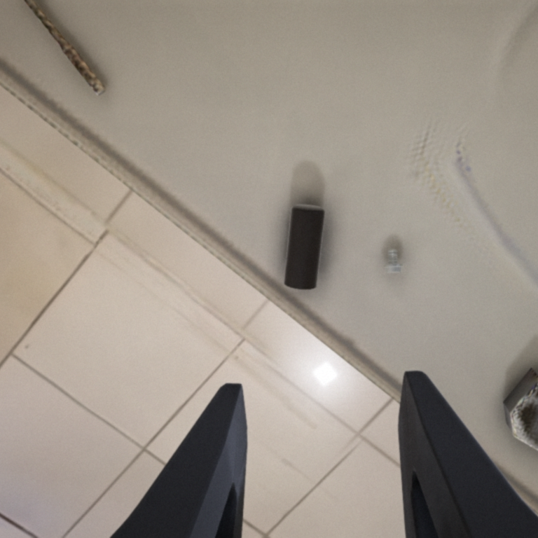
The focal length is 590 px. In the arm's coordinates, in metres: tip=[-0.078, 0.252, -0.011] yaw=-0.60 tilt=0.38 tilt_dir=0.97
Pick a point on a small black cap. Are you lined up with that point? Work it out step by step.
Small black cap: at (298, 260)
Spot straight below the gripper: (321, 268)
Gap right in the picture: about -0.006 m
Gap up in the picture: about 0.005 m
Picture right, in the arm's axes = (cos(yaw), sin(yaw)) = (cos(-0.60), sin(-0.60)) = (0.825, -0.565)
Picture up, in the arm's axes = (-sin(yaw), cos(yaw)) = (0.565, 0.825)
Move = gap right * picture right + gap up * picture up = -0.006 * (0.825, -0.565) + 0.005 * (0.565, 0.825) = (-0.002, 0.008) m
New position = tip + move = (-0.078, 0.252) + (-0.002, 0.008) = (-0.080, 0.260) m
Distance to move = sqrt((-0.002)^2 + 0.008^2) = 0.008 m
Lined up (within 0.02 m)? 0.008 < 0.02, so yes
